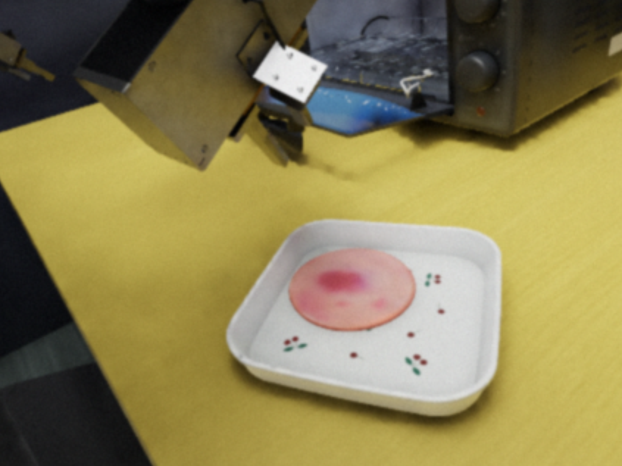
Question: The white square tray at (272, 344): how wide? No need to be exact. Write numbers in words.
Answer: Six inches

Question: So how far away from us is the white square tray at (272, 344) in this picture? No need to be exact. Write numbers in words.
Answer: Twelve inches

